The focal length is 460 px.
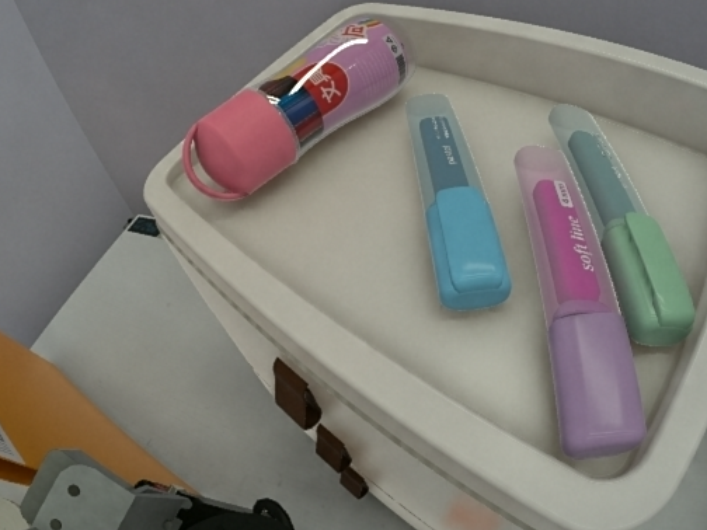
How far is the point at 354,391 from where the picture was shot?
0.137 meters

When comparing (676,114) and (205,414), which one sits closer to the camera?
(676,114)

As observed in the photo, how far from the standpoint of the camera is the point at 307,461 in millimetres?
366

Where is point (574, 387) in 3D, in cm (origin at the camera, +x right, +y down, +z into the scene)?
(5.9, 3.3, 11.0)

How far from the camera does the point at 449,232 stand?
149 millimetres

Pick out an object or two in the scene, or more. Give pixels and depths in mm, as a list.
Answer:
- green capped marker (606, 196): 146 mm
- purple capped marker (559, 196): 152 mm
- pink cylindrical pencil case (324, 75): 202 mm

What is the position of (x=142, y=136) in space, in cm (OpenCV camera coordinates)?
(-26.5, -15.9, 51.6)

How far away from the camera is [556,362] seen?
0.119 meters

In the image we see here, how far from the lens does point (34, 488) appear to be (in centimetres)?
15.2

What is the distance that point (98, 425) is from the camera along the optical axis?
35.2 cm

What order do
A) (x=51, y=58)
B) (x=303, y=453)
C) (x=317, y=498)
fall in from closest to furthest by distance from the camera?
(x=317, y=498) → (x=303, y=453) → (x=51, y=58)

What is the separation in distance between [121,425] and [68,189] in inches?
13.75

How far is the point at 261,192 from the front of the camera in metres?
0.215

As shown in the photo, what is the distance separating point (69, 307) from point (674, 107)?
666 millimetres

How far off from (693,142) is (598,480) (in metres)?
0.167

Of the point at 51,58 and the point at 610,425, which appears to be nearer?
the point at 610,425

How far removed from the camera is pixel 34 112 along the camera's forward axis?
1.551ft

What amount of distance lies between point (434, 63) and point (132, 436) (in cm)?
42.7
